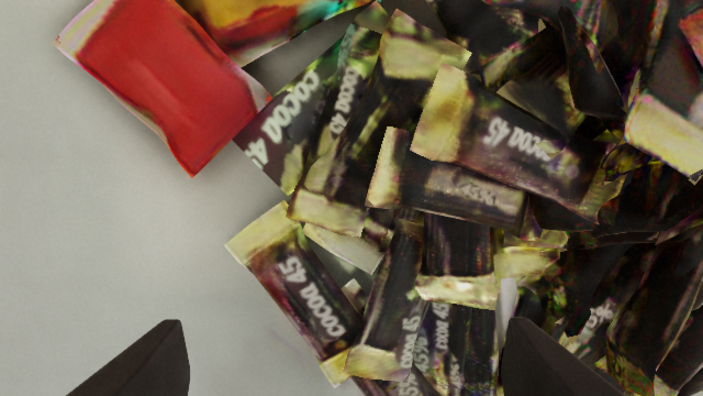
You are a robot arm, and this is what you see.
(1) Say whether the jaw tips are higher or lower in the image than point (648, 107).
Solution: lower
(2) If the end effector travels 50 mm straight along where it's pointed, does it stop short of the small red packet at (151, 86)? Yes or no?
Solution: yes
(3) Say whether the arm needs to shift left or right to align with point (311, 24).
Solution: left
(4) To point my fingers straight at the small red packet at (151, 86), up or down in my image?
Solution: up
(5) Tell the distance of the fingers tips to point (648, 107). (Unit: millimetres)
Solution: 107 mm
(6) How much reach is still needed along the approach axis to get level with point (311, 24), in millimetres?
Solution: 113 mm
